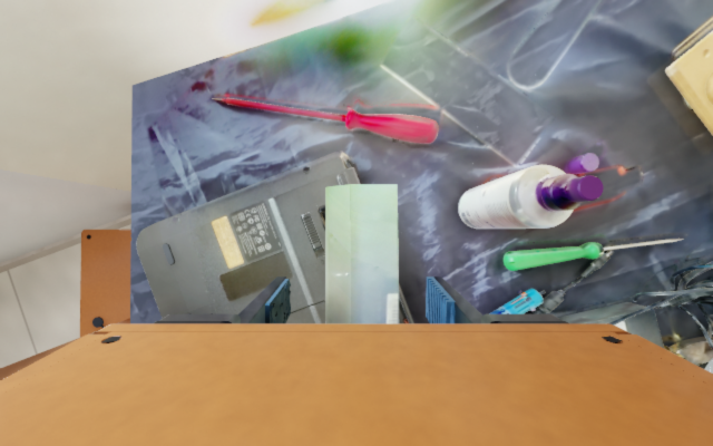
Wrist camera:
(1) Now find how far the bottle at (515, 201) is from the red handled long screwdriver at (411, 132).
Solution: About 145mm.
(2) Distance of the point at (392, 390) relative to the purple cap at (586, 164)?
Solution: About 378mm.
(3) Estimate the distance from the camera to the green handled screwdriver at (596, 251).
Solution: About 331mm.
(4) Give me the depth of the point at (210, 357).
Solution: About 74mm.
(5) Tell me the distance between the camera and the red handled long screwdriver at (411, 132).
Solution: About 327mm.
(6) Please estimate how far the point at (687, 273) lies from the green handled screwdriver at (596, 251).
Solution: About 118mm.
